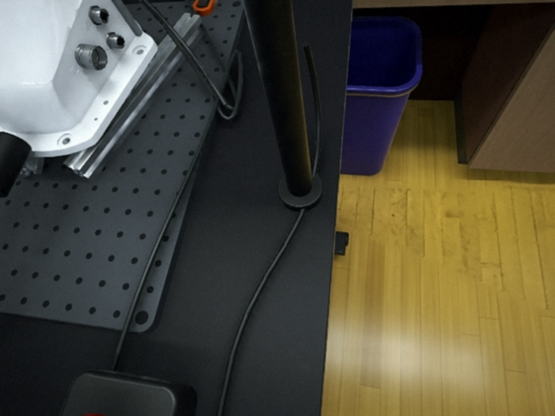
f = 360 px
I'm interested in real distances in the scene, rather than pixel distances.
**Please estimate how far the point at 355,232 lies from the point at 487,361.**
around 54.7cm

**What is the Euclidean distance between the point at 528,298 and the point at 112,205?**
around 122.7cm

**I'd like the distance from the camera to the point at 112,205.**
around 37.9cm

**In this picture, how far from the camera is the point at 528,298?**
around 110.0cm

**Check whether the point at 487,361 lies at a greater depth than the point at 24,159. (Y/N)**
Y

**Can you tell how far the point at 401,162 is from the camera?**
around 137.2cm

**The point at 355,232 is less than 54cm from camera, true? (Y/N)**
N

**Find the depth of the point at 303,269.**
around 33.0cm

